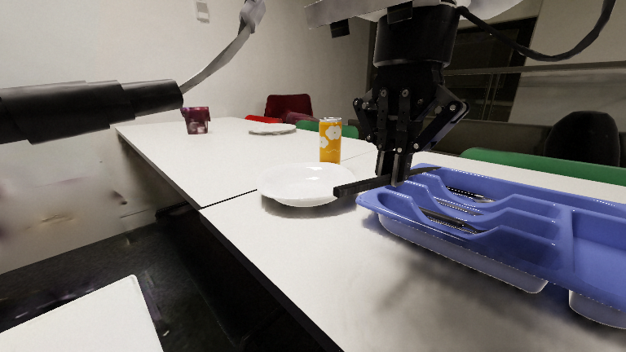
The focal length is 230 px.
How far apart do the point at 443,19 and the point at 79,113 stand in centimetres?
25.8

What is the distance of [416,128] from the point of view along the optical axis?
0.821 ft

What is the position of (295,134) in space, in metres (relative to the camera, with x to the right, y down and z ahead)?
(-0.090, -0.215, 1.180)

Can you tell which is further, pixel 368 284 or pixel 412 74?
pixel 368 284

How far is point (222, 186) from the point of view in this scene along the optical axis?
1.835 feet

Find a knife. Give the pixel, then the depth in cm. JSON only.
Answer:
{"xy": [370, 182], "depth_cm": 24.8}

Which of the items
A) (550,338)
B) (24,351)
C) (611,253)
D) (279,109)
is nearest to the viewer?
(24,351)

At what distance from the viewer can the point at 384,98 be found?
250mm

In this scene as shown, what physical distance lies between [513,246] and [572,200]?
21.1 cm

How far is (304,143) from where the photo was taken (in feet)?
3.25

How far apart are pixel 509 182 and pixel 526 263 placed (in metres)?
0.27

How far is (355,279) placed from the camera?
286 millimetres

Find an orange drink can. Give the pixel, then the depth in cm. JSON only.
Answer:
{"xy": [326, 140], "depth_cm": 58.0}

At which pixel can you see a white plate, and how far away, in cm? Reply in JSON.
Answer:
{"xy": [308, 181], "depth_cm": 57.2}

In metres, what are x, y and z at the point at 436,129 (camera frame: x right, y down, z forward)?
(0.117, -0.045, 0.219)

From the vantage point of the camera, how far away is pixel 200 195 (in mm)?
509

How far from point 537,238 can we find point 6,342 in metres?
0.55

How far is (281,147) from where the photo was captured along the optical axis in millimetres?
912

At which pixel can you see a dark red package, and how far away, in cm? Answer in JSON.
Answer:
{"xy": [196, 121], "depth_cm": 117.7}

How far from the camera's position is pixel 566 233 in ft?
0.95

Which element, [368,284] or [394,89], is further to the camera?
[368,284]
